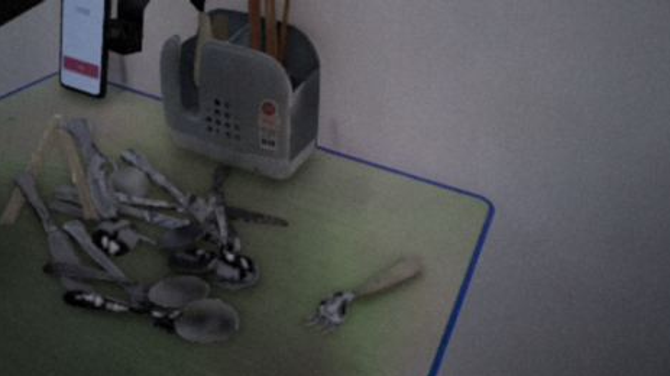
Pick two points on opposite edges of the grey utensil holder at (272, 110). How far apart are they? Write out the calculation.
Physical size ≈ 18.5 cm
Opposite edges: (159, 69), (318, 109)
Apparent size = √((318 - 159)² + (109 - 69)²) = 164 px
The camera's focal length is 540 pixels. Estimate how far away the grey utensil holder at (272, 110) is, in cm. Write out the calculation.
Depth = focal length · physical size / apparent size = 540 · 18.5 / 164 = 60.9 cm
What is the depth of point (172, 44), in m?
0.584
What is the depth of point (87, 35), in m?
0.719
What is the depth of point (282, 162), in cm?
60.2
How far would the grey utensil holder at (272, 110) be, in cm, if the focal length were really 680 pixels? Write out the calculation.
Depth = focal length · physical size / apparent size = 680 · 18.5 / 164 = 76.7 cm
